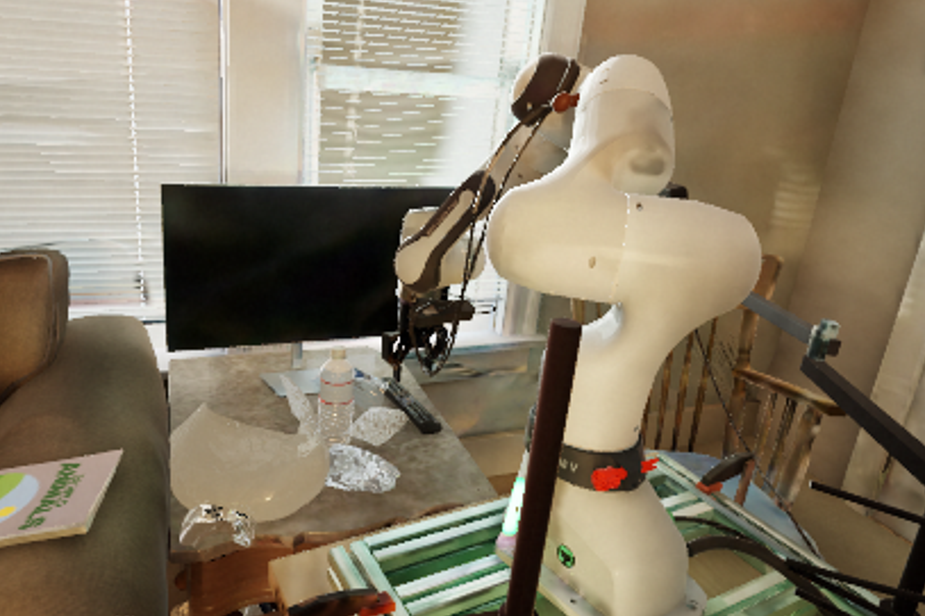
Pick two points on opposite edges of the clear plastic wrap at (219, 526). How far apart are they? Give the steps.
Physical span ≈ 10.5 cm
Edge pixels: (182, 526), (254, 526)
Span in pixels = 254 - 182 = 72 px
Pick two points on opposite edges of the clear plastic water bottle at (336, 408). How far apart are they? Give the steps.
Physical span ≈ 17.4 cm
Edge pixels: (336, 359), (336, 450)
Span in pixels = 450 - 359 = 91 px
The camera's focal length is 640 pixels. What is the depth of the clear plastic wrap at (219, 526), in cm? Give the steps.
Depth = focal length · physical span / span in pixels = 640 · 10.5 / 72 = 93.3 cm
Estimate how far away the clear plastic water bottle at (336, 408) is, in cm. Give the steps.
Depth = focal length · physical span / span in pixels = 640 · 17.4 / 91 = 122.4 cm
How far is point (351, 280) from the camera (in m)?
1.389
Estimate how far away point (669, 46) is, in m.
1.824
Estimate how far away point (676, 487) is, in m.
0.851
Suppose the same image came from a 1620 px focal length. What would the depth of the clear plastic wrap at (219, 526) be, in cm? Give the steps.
Depth = focal length · physical span / span in pixels = 1620 · 10.5 / 72 = 236.2 cm
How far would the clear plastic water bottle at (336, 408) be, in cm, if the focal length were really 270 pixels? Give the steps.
Depth = focal length · physical span / span in pixels = 270 · 17.4 / 91 = 51.6 cm
